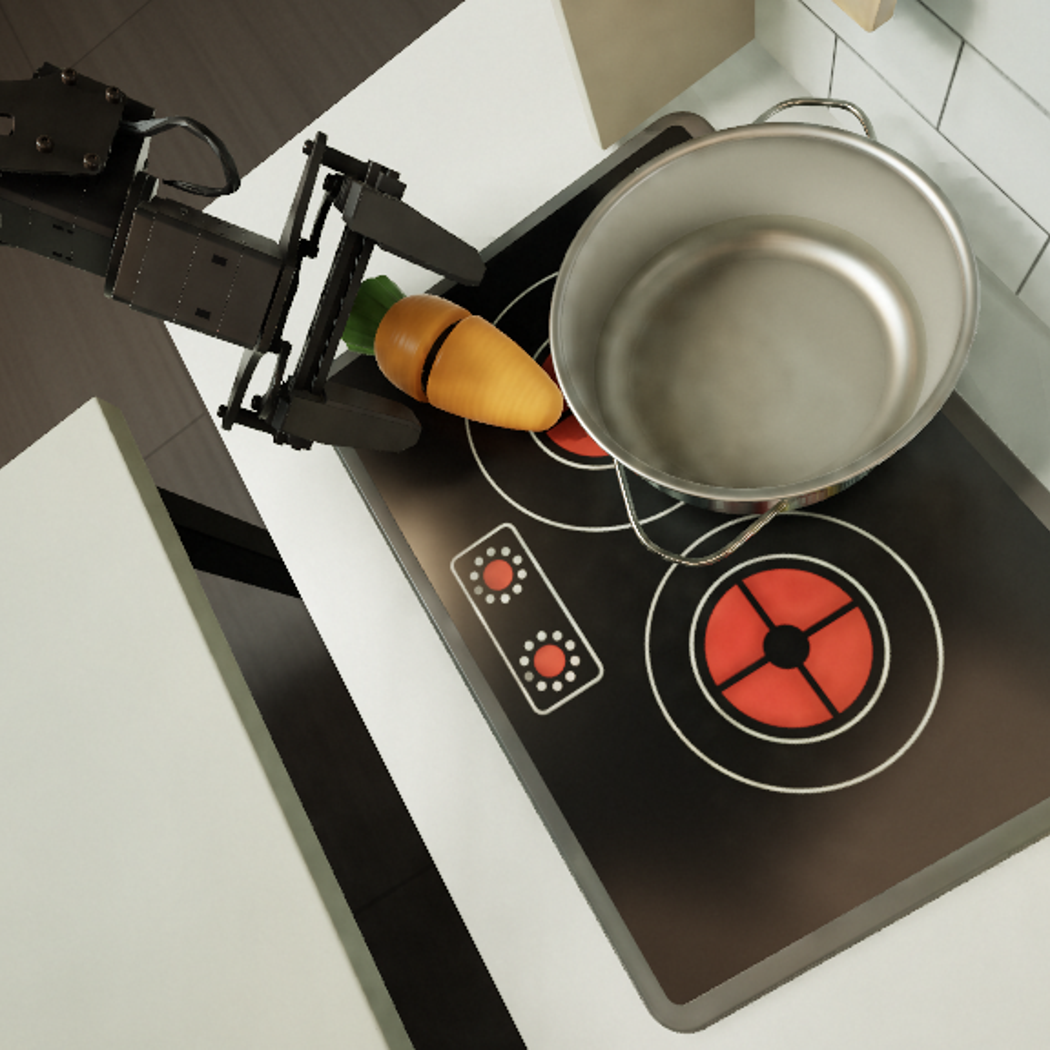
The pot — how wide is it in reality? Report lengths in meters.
Approximately 0.121 m
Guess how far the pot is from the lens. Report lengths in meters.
Approximately 0.306 m
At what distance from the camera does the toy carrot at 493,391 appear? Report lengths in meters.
Approximately 0.301 m
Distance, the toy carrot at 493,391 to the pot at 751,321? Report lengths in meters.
Approximately 0.095 m
